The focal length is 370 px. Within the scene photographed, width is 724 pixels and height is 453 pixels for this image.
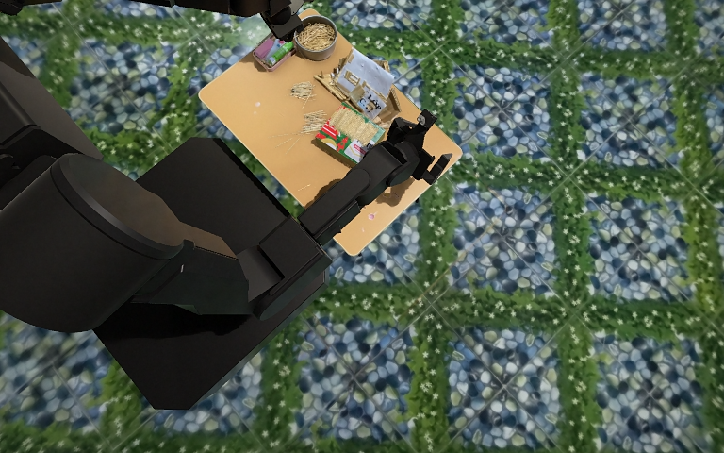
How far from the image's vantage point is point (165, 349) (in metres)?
1.01

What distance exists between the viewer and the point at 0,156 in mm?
291

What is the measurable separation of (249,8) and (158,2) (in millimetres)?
165

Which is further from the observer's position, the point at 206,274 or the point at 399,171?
the point at 399,171

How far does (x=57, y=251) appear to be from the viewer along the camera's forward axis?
0.907 feet

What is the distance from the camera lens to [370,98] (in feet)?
3.17

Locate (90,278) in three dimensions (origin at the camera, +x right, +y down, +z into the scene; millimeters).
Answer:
(-212, 41, 291)

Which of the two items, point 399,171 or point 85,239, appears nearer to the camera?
point 85,239

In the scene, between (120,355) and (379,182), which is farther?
(120,355)

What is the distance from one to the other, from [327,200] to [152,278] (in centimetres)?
34.2

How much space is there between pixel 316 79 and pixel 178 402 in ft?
3.07

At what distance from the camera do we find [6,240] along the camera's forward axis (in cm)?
27.5

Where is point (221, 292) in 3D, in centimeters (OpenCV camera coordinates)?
(-19.1, 8.9, 50.5)

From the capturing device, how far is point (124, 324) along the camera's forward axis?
40.06 inches

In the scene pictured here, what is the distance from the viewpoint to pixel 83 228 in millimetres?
278

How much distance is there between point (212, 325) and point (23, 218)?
81.2 cm

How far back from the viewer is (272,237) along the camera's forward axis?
65.6 centimetres
